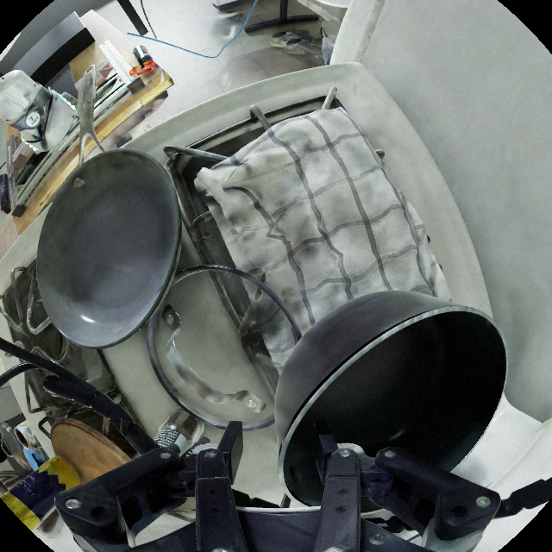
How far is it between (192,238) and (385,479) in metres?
0.238

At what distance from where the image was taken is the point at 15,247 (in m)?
0.225

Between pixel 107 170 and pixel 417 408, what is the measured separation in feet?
1.383

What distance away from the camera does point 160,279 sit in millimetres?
218

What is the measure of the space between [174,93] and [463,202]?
1.686 metres

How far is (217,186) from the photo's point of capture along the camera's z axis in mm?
175

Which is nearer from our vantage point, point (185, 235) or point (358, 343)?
point (358, 343)

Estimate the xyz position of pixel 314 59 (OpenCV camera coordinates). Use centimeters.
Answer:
(26.2, -148.2, 118.6)

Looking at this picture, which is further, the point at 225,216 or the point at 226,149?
the point at 226,149

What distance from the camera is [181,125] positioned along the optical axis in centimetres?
23.6

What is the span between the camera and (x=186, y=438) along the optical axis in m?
0.186

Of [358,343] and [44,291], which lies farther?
[44,291]

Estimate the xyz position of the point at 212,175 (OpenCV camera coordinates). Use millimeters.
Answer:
(-49, -78, 175)

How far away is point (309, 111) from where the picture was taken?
9.91 inches

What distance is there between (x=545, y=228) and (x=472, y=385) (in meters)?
0.177

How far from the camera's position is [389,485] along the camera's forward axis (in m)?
0.068

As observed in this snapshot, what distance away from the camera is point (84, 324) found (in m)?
0.204

